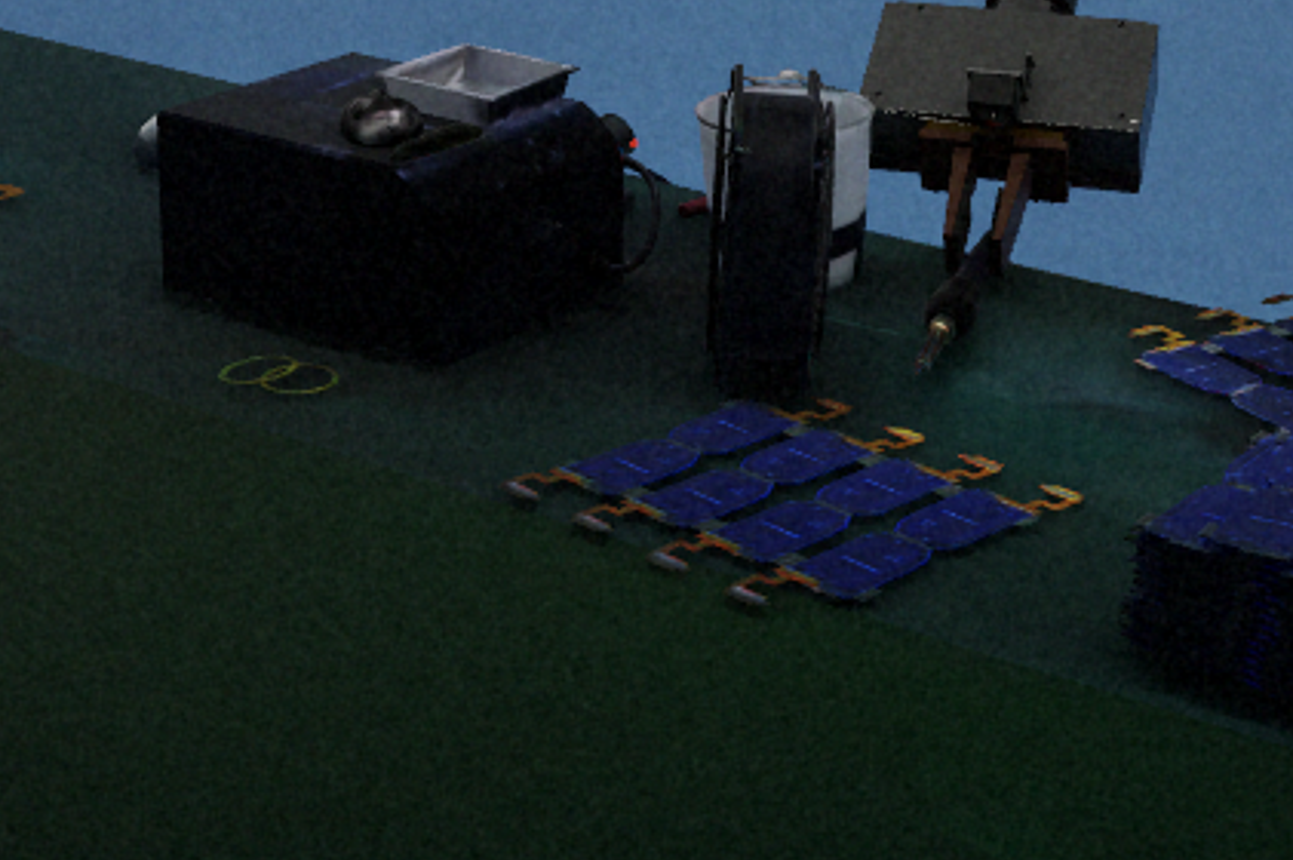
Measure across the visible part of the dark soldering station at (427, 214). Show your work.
True size ≈ 22.1 cm
Edge pixels: (157, 156), (622, 257)
Apparent size = sqrt((622 - 157)^2 + (257 - 156)^2) = 476 px
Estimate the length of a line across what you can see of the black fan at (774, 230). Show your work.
True size ≈ 5.4 cm
Edge pixels: (710, 227), (831, 234)
Apparent size = sqrt((831 - 710)^2 + (234 - 227)^2) = 121 px
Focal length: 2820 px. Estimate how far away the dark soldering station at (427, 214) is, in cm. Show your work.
Depth = focal length * true size / apparent size = 2820 * 22.1 / 476 = 130.9 cm
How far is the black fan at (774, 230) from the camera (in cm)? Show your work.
Depth = focal length * true size / apparent size = 2820 * 5.4 / 121 = 125.9 cm
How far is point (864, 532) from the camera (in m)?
1.10
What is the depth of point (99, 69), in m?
1.69
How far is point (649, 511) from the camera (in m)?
1.10
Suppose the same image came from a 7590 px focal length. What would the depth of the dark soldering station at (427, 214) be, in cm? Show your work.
Depth = focal length * true size / apparent size = 7590 * 22.1 / 476 = 352.4 cm
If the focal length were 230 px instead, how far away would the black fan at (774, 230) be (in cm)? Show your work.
Depth = focal length * true size / apparent size = 230 * 5.4 / 121 = 10.3 cm
